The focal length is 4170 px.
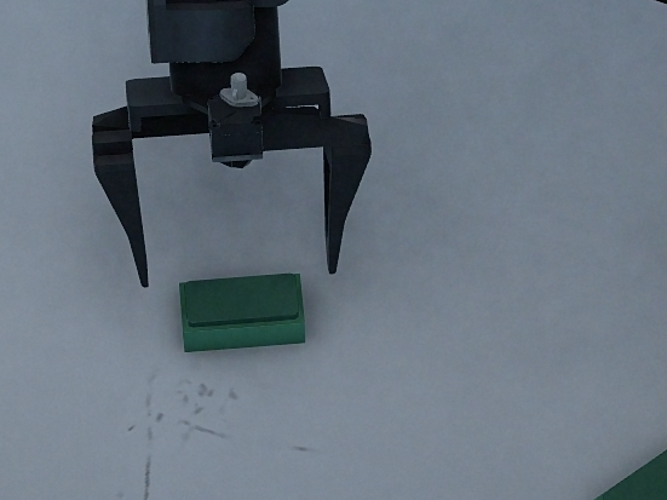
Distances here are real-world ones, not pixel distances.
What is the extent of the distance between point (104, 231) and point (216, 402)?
125 millimetres

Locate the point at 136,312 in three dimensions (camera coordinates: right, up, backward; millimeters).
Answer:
(-104, -33, -2198)

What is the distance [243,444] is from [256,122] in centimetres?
20.3

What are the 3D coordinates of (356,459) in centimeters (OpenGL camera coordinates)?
(1.2, -10.8, -214.4)

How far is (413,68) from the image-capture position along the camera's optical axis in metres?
2.289

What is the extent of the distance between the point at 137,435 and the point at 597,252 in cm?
26.6

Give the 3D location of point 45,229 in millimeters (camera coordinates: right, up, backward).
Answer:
(-154, 11, -2230)

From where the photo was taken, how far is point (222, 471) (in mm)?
2141

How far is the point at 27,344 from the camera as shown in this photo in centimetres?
218.7

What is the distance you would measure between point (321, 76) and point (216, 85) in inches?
2.55

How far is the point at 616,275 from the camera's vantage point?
220.8 cm

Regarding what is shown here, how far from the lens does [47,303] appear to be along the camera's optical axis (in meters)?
2.202

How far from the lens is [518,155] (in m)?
2.254

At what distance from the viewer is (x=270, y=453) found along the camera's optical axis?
7.043ft

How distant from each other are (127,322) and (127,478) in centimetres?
9.7

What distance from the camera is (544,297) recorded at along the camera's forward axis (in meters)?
2.200

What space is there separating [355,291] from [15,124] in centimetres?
21.6

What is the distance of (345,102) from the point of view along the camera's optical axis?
2276 mm
